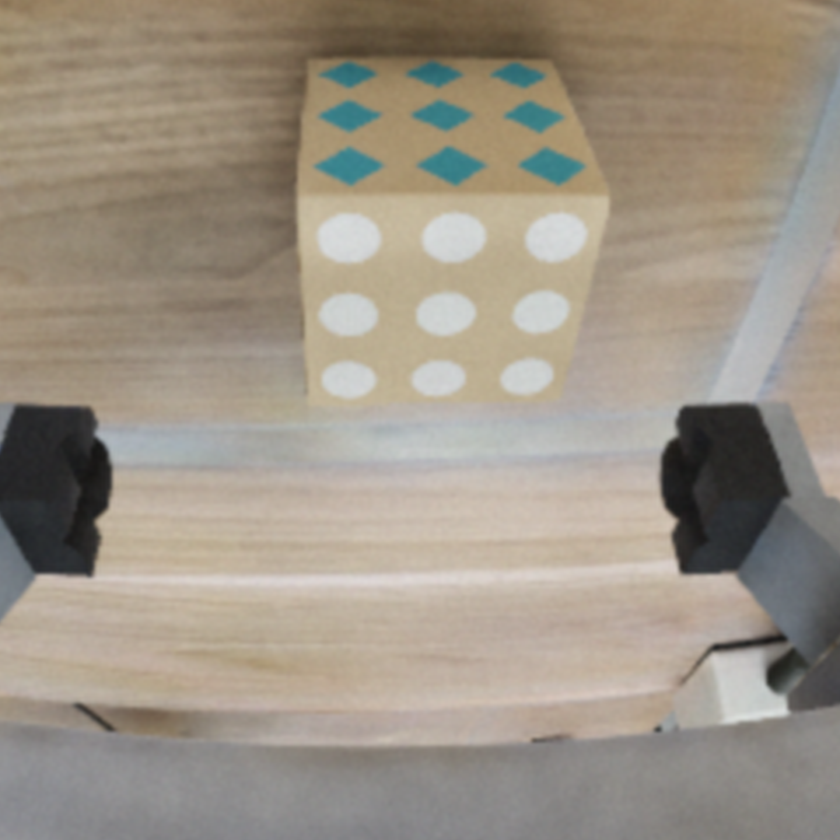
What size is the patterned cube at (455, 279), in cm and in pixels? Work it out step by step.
Actual size ≈ 7.5 cm
Opposite edges: (455, 60), (455, 402)
Apparent size = 402 − 60 = 342 px
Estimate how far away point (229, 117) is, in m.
0.20
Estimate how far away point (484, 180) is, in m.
0.15
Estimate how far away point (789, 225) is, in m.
0.22
